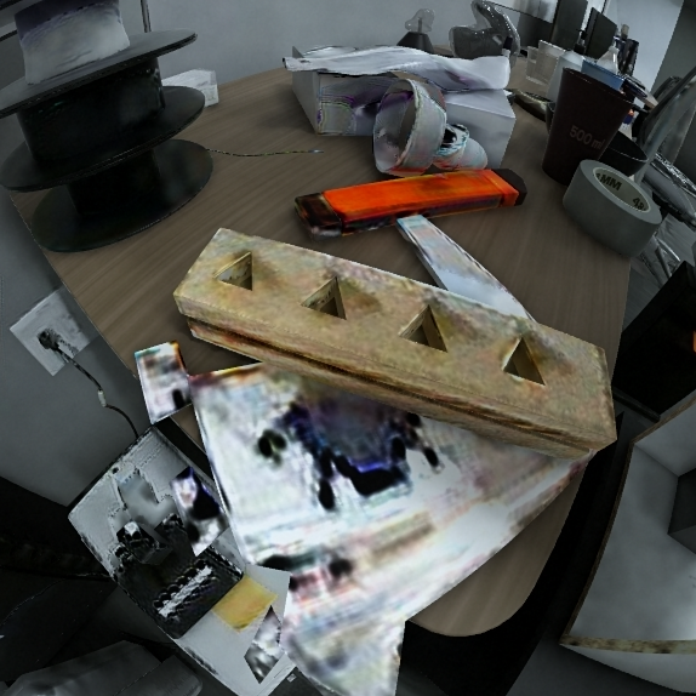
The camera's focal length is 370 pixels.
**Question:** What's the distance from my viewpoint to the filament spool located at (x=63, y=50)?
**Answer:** 14.3 cm

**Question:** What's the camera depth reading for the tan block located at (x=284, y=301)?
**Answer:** 17.1 cm

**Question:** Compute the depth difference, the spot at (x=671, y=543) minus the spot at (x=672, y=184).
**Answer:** -80.5 cm

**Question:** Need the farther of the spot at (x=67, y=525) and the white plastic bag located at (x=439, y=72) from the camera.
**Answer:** the spot at (x=67, y=525)

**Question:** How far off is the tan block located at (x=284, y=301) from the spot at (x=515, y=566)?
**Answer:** 17.4 cm

